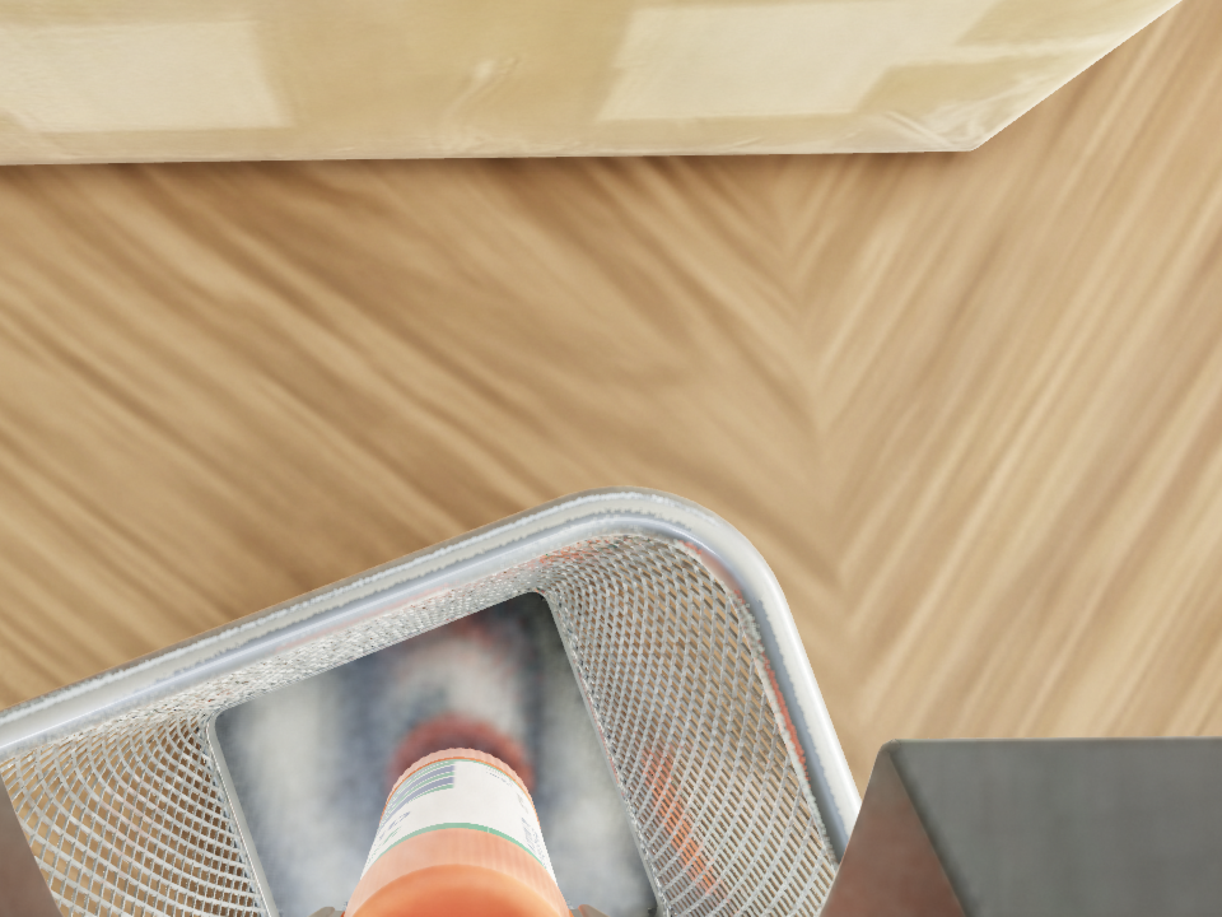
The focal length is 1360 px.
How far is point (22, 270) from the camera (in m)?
0.253
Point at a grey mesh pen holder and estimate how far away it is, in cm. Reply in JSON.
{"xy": [489, 656], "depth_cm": 24.9}
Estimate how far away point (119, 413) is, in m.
0.252
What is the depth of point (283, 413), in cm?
25.2
